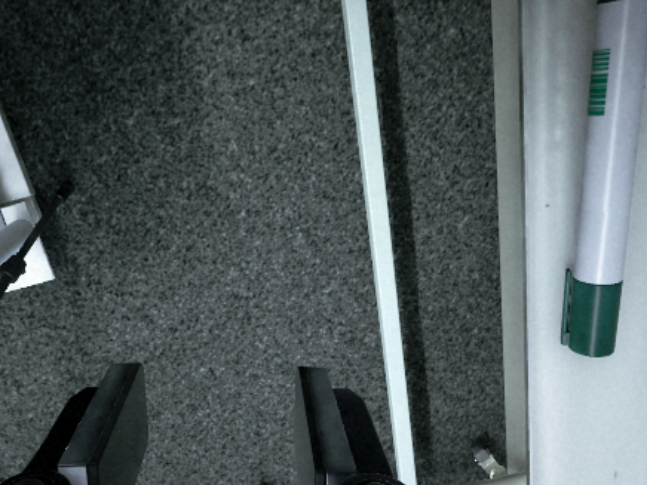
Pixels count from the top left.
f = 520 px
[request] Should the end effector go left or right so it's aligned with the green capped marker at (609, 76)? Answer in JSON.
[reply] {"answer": "right"}
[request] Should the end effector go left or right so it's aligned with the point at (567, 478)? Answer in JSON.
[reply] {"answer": "right"}
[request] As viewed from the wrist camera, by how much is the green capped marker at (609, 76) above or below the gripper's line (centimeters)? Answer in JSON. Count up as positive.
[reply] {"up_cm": 7.4}
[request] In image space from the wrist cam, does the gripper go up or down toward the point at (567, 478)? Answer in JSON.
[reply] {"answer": "down"}
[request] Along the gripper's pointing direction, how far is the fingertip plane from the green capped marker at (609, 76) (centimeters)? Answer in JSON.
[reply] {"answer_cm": 9.4}
